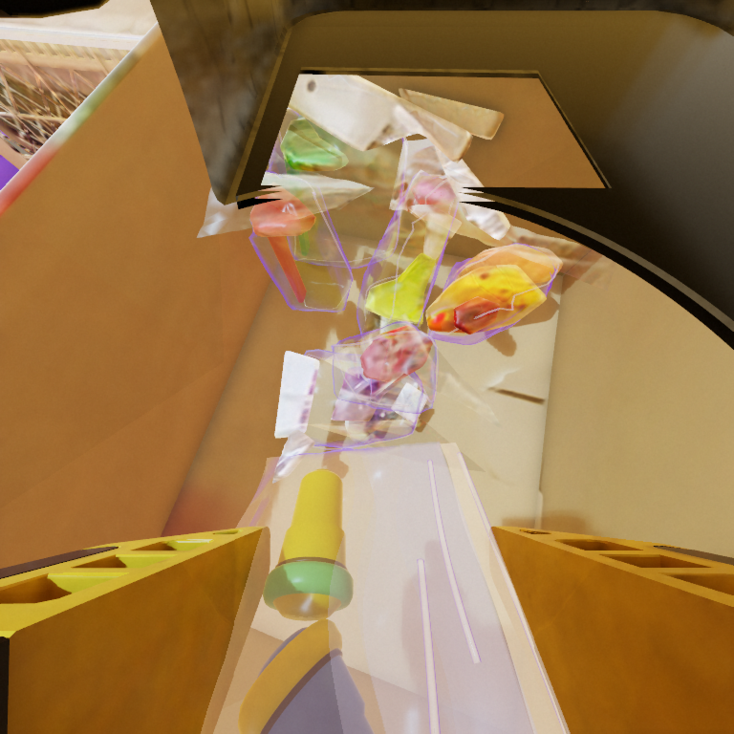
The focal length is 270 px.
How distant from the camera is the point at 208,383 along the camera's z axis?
0.766ft

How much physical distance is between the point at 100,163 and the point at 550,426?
1.072ft

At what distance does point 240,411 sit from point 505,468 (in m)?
0.237

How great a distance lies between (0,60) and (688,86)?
47.9 centimetres

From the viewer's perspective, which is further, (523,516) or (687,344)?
(523,516)

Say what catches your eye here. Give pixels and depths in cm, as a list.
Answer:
- bagged toy (489, 305): 19.0 cm

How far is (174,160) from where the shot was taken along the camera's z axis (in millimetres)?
155

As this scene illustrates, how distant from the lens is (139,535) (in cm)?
20.0

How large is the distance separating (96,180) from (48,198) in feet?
0.072

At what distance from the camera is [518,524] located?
21.5 centimetres

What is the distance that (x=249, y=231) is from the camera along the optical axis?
0.236 metres

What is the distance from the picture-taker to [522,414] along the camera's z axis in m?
0.240

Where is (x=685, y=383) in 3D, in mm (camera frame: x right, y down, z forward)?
(157, 8, 134)

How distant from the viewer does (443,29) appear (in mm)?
25

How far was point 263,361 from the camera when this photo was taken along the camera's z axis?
10.39 inches

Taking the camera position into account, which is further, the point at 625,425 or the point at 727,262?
the point at 625,425

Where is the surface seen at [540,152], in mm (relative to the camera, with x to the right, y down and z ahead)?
(119, -147, 186)
